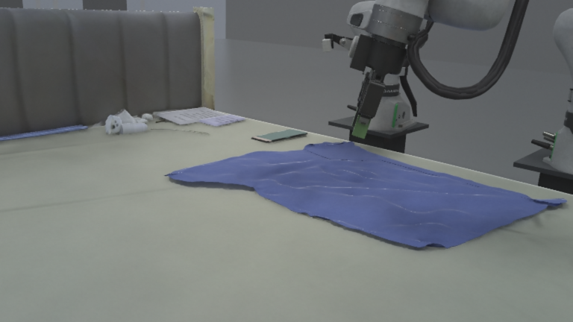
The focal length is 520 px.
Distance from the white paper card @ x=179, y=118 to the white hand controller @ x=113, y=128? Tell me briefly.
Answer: 0.26 metres
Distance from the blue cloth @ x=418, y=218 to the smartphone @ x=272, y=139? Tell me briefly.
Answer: 0.64 metres
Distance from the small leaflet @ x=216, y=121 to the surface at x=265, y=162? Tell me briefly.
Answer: 0.48 metres
